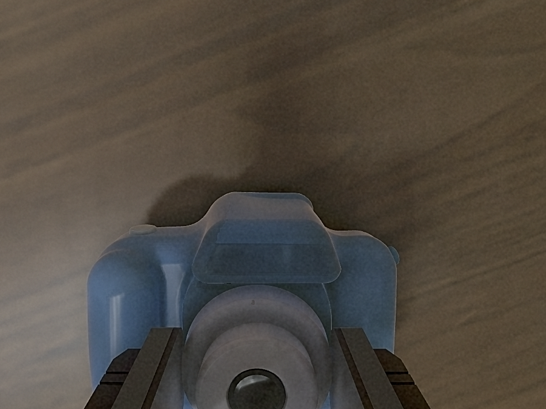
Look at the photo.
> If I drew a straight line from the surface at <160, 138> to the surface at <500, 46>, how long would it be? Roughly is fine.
Roughly 11 cm.
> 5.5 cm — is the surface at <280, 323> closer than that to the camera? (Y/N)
N
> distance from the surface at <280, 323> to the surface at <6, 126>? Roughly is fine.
Around 11 cm, point to point.
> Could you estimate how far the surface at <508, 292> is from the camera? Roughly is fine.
17 cm, roughly.
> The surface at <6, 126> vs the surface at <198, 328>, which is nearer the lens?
That's the surface at <198, 328>.
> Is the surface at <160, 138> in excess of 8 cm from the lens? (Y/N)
Y
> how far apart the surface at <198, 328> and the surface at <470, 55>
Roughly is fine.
That's roughly 11 cm.
